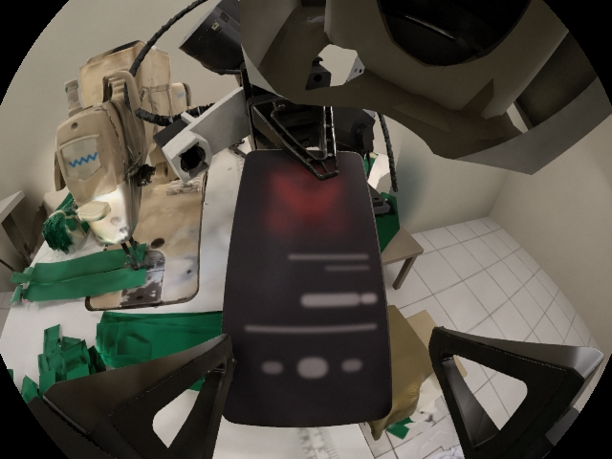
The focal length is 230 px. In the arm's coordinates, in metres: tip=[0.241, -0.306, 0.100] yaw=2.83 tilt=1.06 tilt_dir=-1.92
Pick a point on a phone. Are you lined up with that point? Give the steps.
Phone: pixel (327, 264)
Going straight down, the gripper lands at: (334, 353)
Gap right in the picture ≈ -0.003 m
Gap up in the picture ≈ 0.040 m
Picture right, in the arm's axes = (cos(yaw), sin(yaw)) = (cos(2.83), sin(2.83)) = (-0.952, 0.307)
Picture up, in the arm's axes = (-sin(yaw), cos(yaw)) = (-0.307, -0.952)
Move = gap right * picture right + gap up * picture up = -0.003 * (-0.952, 0.307) + 0.040 * (-0.307, -0.952) = (-0.009, -0.039) m
Target = tip + move = (0.241, -0.306) + (-0.009, -0.039) = (0.232, -0.345) m
Distance to move = sqrt((-0.009)^2 + (-0.039)^2) = 0.040 m
Lined up (within 0.02 m)? 0.040 >= 0.02, so no
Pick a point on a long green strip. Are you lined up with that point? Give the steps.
Long green strip: pixel (83, 270)
Going straight down, the gripper lands at: (334, 353)
Gap right in the picture ≈ -0.350 m
Gap up in the picture ≈ 0.103 m
Picture right, in the arm's axes = (cos(yaw), sin(yaw)) = (cos(2.83), sin(2.83)) = (-0.952, 0.307)
Picture up, in the arm's axes = (-sin(yaw), cos(yaw)) = (-0.307, -0.952)
Move = gap right * picture right + gap up * picture up = -0.350 * (-0.952, 0.307) + 0.103 * (-0.307, -0.952) = (0.302, -0.206) m
Target = tip + move = (0.241, -0.306) + (0.302, -0.206) = (0.543, -0.512) m
Distance to move = sqrt(0.302^2 + (-0.206)^2) = 0.366 m
Lined up (within 0.02 m)? 0.366 >= 0.02, so no
